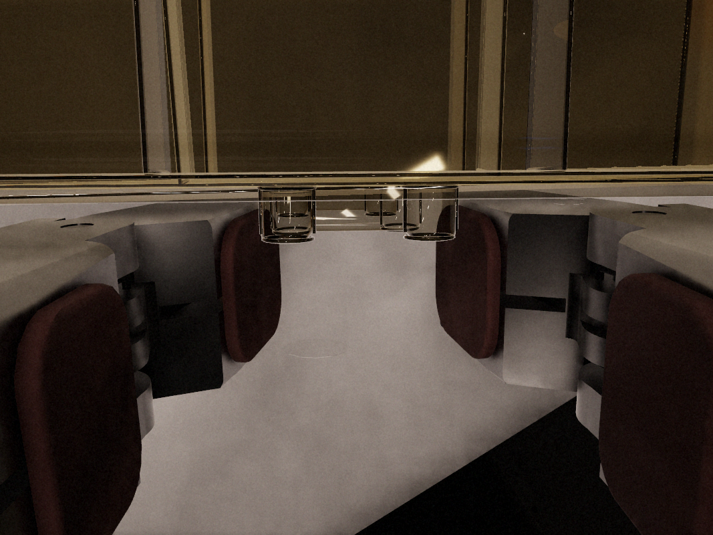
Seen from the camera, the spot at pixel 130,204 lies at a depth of eighteen centimetres.
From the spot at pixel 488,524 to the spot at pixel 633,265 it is thirty centimetres.
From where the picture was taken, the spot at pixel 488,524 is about thirty-four centimetres away.
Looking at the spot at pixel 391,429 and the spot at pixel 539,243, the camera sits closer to the spot at pixel 539,243.
